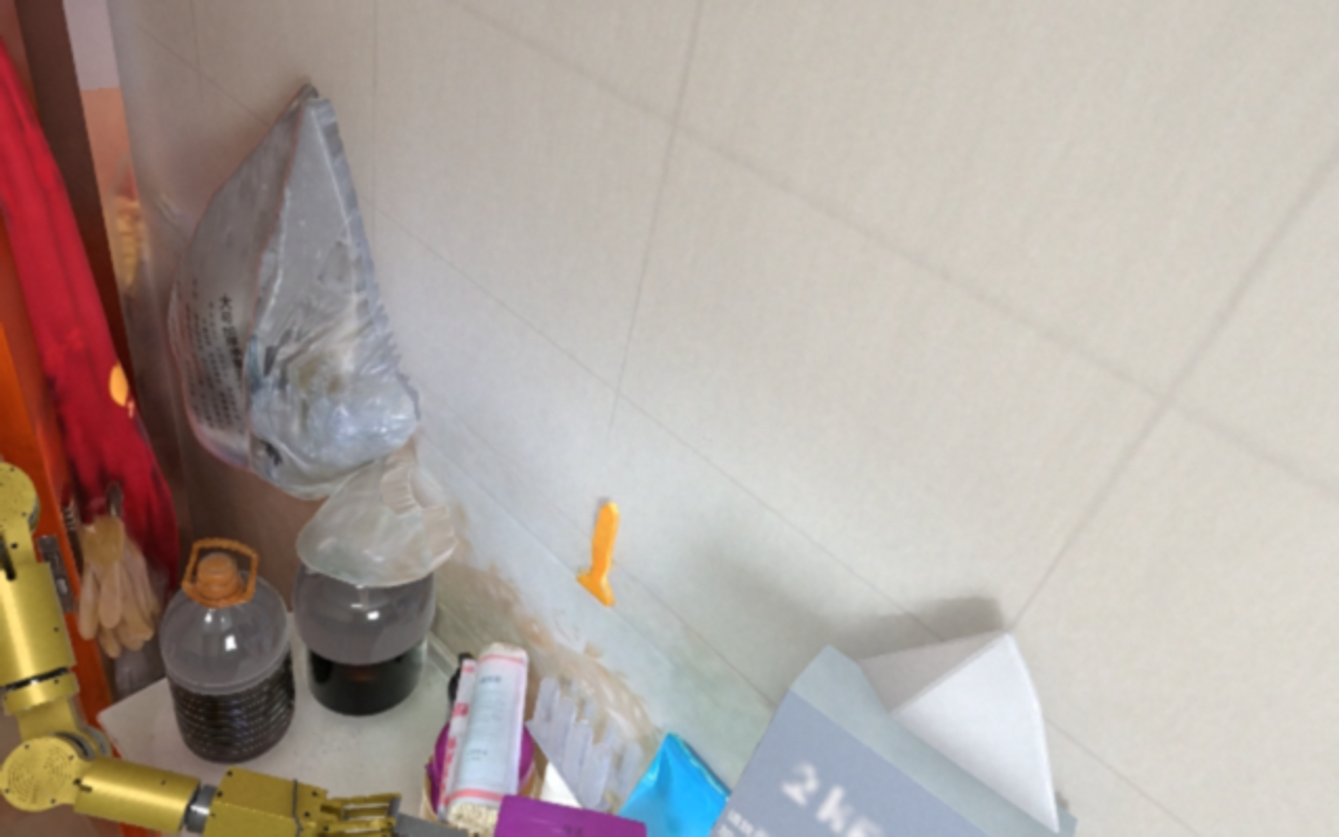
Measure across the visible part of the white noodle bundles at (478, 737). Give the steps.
Physical size ≈ 9.6 cm
Endpoints: (447, 733), (520, 744)
Apparent size = √((520 − 447)² + (744 − 733)²) = 74 px
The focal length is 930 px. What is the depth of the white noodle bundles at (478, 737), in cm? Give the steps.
Distance from the camera = focal length × physical size ÷ apparent size = 930 × 9.6 ÷ 74 = 120.6 cm
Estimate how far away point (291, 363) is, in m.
1.218
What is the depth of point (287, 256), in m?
1.223
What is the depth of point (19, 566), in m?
0.899
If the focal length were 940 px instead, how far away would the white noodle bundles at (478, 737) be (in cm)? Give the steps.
Distance from the camera = focal length × physical size ÷ apparent size = 940 × 9.6 ÷ 74 = 121.9 cm
